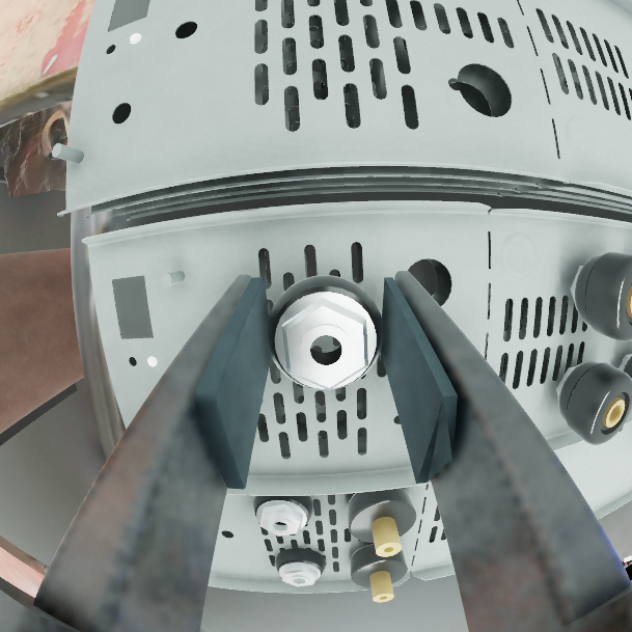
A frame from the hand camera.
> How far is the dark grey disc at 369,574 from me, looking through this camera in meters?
~0.133 m.
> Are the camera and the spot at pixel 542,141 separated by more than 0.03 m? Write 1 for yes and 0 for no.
1
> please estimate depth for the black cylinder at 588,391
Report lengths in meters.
~0.086 m.
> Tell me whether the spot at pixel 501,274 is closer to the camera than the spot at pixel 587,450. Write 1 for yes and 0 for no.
1
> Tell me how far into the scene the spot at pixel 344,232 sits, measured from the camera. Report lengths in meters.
~0.099 m.
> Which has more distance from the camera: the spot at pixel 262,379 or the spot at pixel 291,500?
The spot at pixel 291,500.
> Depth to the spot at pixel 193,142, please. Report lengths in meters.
~0.069 m.
